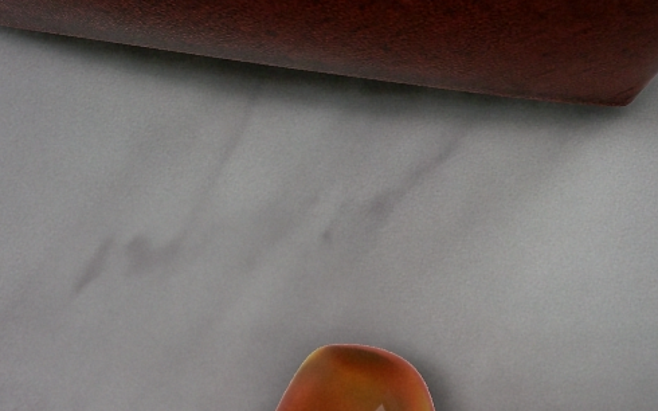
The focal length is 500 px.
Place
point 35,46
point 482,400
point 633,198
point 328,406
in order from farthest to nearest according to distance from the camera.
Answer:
1. point 35,46
2. point 633,198
3. point 482,400
4. point 328,406

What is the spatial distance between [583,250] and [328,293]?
0.331ft

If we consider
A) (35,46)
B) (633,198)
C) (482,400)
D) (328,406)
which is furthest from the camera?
(35,46)

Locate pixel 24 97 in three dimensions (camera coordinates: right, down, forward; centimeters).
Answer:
(-13.2, -4.7, 22.0)

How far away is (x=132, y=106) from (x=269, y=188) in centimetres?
7.2

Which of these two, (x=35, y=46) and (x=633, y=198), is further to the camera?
(x=35, y=46)

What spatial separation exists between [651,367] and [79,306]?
212 mm

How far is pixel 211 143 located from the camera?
0.210 metres

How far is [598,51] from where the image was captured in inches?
6.31

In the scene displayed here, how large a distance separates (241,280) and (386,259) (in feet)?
0.185

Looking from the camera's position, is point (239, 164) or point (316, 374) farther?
point (239, 164)

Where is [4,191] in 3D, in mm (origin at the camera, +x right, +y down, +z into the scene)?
(-131, -6, 206)

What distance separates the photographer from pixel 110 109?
21.7 cm

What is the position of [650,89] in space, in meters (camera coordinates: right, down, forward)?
(0.141, -0.051, 0.213)

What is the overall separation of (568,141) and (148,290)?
18.0 centimetres

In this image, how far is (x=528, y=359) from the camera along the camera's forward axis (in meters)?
0.179

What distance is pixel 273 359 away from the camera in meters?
0.182

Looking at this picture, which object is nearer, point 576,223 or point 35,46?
point 576,223

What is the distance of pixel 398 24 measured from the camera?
0.498 ft

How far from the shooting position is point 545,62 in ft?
0.551

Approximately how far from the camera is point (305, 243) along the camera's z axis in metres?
0.195

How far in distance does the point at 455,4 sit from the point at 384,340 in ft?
0.382

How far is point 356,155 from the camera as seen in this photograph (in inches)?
8.14
